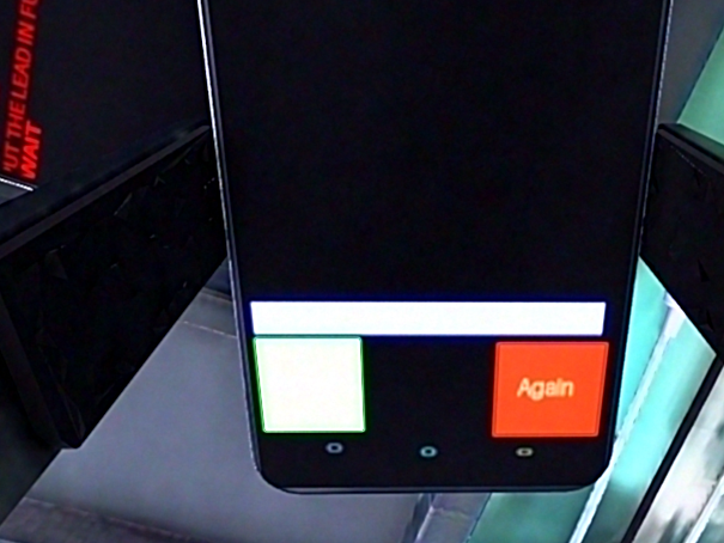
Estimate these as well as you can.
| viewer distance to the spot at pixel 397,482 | 0.105 m. |
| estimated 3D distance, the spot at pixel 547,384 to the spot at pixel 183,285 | 0.066 m. |
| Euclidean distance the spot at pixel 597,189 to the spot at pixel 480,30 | 0.032 m. |
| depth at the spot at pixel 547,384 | 0.093 m. |
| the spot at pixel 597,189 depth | 0.080 m. |
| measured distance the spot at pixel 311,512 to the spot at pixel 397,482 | 0.088 m. |
